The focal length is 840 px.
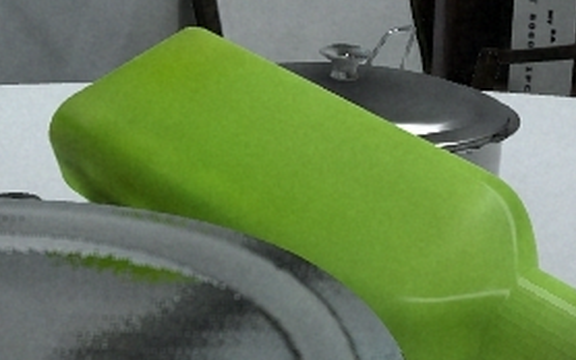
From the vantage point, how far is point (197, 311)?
9.0cm

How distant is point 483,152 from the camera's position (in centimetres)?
20.9

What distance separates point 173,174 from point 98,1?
1.001m

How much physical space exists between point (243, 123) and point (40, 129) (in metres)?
0.181

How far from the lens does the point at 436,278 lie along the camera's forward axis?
0.434 ft

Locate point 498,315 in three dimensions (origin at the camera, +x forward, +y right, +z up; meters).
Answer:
(0.130, 0.033, -0.021)

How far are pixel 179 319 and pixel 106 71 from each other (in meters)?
1.092

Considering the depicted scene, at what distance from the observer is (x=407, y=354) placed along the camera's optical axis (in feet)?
0.429

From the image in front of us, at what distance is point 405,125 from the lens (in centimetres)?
20.4

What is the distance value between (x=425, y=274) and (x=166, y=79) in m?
0.070

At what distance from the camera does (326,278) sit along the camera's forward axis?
9.8 cm

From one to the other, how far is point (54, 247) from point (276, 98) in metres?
0.068

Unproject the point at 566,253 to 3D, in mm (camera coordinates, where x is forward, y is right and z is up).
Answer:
(206, 70, -19)

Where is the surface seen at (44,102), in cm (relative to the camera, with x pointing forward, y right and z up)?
(36.8, -9.8, 3.3)

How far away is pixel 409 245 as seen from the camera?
0.450 feet

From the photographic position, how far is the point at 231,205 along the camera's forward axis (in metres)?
0.148

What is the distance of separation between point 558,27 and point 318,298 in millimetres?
1481

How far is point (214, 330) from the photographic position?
0.087 meters
